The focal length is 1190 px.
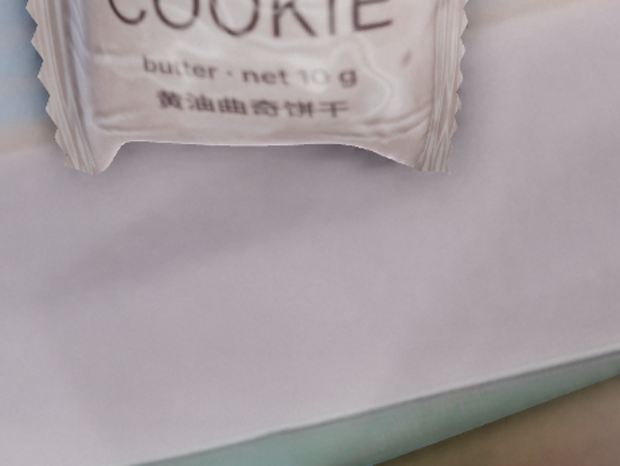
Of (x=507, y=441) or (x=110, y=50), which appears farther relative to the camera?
(x=507, y=441)

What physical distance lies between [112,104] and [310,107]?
26 millimetres

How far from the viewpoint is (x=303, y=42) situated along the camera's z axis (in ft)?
0.464

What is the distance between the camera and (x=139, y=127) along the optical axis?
155 mm

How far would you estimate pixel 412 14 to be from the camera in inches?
5.88

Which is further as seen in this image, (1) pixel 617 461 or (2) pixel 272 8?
(1) pixel 617 461

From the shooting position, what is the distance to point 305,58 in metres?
0.143

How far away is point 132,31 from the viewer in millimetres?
147

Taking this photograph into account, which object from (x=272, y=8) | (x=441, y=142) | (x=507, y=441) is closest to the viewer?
(x=272, y=8)

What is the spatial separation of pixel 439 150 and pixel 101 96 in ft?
0.155

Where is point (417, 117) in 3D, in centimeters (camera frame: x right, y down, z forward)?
(1.4, -1.5, 15.9)

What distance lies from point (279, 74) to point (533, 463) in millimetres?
75

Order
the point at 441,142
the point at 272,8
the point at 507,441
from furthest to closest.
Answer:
the point at 507,441 → the point at 441,142 → the point at 272,8

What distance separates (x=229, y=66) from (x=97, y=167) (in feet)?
0.115

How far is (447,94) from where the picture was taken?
161mm

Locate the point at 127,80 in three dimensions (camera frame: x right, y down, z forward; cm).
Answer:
(-2.3, -1.9, 15.0)

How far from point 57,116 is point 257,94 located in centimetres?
3.8

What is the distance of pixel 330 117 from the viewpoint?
14.8 centimetres

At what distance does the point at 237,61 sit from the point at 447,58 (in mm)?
31

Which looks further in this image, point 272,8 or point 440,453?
point 440,453

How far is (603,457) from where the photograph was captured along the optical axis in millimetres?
173

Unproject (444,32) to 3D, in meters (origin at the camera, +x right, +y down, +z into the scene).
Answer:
(0.018, -0.026, 0.157)

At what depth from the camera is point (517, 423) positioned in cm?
19.1
